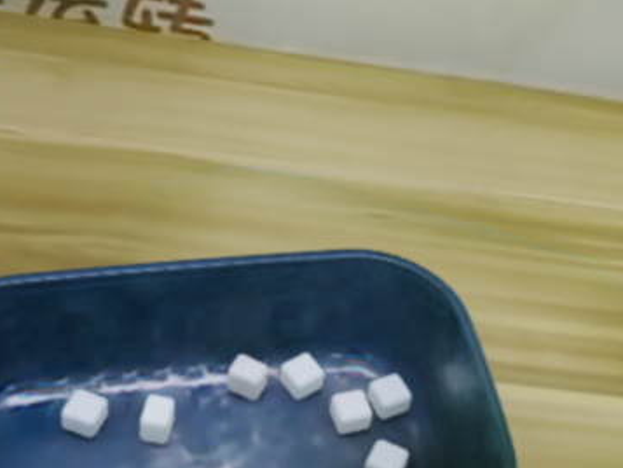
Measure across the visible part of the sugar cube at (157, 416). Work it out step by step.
Actual size ≈ 2.0 cm
Edge pixels: (151, 441), (162, 396)
Size in pixels = √((162 - 151)² + (441 - 396)²) = 46 px
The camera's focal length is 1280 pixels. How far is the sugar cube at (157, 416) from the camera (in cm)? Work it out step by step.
Depth = focal length × actual size / size in pixels = 1280 × 2.0 / 46 = 55.7 cm
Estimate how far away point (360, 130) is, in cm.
76.0
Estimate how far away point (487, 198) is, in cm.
73.5
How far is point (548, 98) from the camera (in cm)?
81.3
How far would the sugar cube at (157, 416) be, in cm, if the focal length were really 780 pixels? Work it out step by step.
Depth = focal length × actual size / size in pixels = 780 × 2.0 / 46 = 33.9 cm
